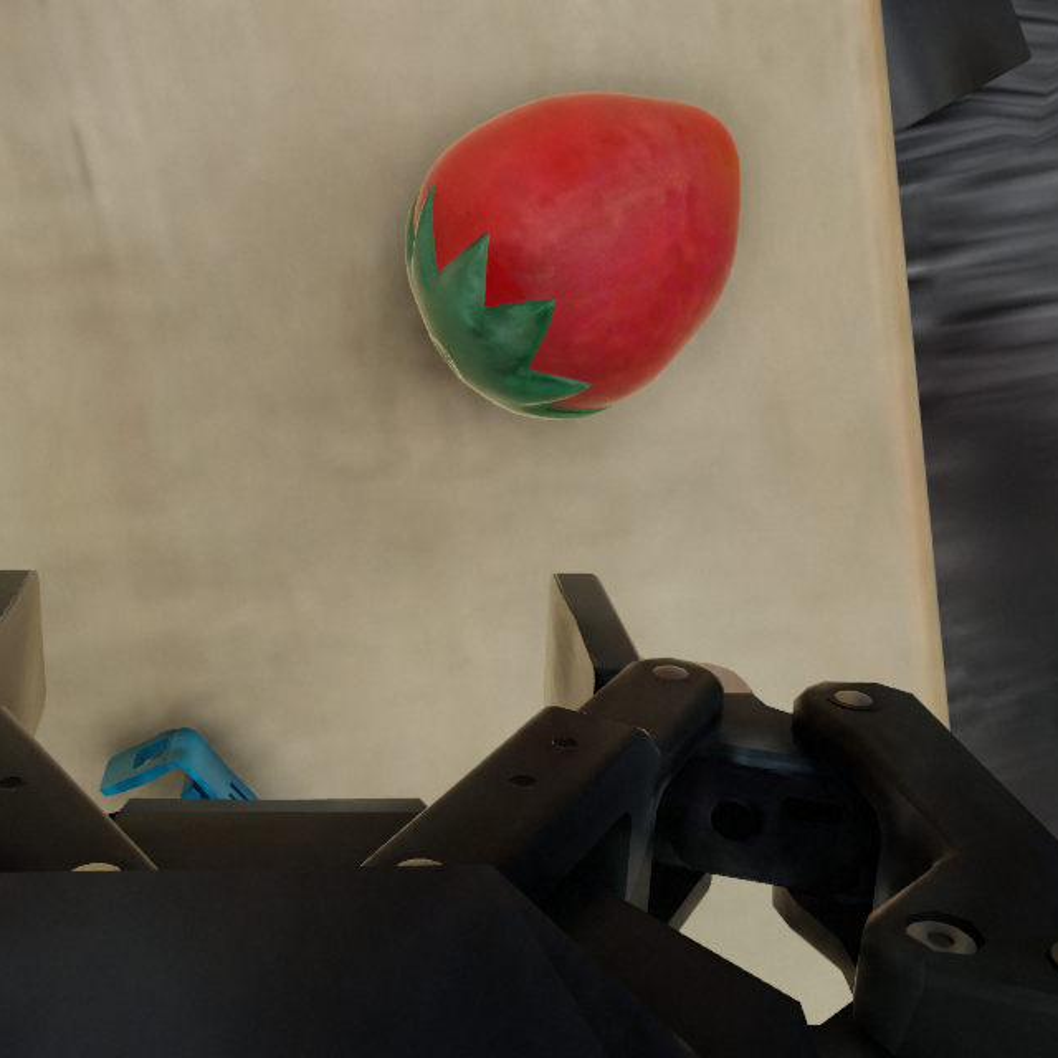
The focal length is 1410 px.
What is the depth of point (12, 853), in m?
0.113
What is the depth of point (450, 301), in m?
0.190
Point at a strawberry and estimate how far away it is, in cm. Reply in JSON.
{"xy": [562, 326], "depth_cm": 18.4}
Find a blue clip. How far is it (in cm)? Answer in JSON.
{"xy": [205, 779], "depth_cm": 23.4}
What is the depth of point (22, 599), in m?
0.189
